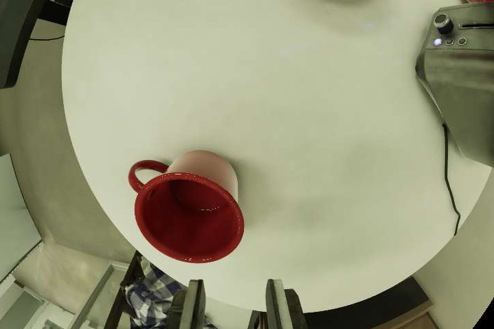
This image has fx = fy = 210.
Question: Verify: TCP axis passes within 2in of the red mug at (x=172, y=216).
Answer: no

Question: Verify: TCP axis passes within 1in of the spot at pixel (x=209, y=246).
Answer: no

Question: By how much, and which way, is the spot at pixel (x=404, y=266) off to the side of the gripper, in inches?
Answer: right 14.2in

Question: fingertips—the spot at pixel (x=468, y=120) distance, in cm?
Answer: ~30.4cm

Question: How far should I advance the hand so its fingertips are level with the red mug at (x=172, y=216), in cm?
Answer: ~11.0cm

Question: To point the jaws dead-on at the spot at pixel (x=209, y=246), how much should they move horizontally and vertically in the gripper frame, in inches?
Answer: left 1.0in, down 1.6in

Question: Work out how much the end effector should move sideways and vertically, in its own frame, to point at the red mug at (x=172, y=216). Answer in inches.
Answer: left 2.6in, down 1.2in

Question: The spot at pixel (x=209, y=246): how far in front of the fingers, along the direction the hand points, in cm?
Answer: ~7.7cm

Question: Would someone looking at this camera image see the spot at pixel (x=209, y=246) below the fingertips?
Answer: no

